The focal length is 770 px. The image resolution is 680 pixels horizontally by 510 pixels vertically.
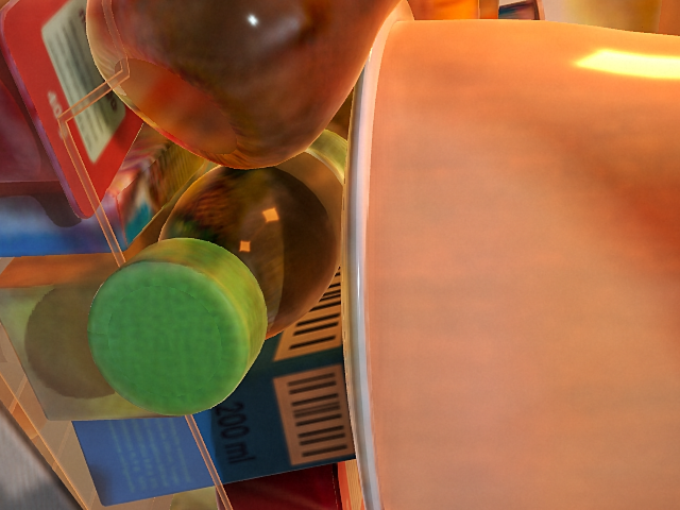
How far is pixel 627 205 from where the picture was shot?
0.147 metres

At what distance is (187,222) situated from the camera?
6.64 inches

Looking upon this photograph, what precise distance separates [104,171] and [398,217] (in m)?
0.063

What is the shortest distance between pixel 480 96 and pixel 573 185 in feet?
0.092

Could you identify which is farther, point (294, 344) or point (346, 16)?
point (294, 344)

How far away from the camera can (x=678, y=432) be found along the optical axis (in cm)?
14.7

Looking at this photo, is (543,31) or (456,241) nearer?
(456,241)

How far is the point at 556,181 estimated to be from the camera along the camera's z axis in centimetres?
14.9

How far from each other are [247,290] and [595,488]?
0.256 feet

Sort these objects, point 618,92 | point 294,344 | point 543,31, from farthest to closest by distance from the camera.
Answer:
point 294,344
point 543,31
point 618,92

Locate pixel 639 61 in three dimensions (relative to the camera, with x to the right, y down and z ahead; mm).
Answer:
(65, -42, 169)

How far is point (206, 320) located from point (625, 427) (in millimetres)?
81

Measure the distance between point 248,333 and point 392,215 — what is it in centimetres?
3.7

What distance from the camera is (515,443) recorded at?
14.8 centimetres

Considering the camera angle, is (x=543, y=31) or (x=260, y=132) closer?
(x=260, y=132)

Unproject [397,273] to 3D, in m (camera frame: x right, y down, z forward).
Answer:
(0.011, 0.004, 0.148)

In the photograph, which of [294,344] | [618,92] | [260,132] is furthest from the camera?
[294,344]

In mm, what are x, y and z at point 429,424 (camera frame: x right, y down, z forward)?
(17, 33, 149)

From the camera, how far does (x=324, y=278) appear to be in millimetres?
189

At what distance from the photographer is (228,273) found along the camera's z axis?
139mm

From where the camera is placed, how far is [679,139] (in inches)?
6.04

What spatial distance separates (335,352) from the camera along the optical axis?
201 millimetres
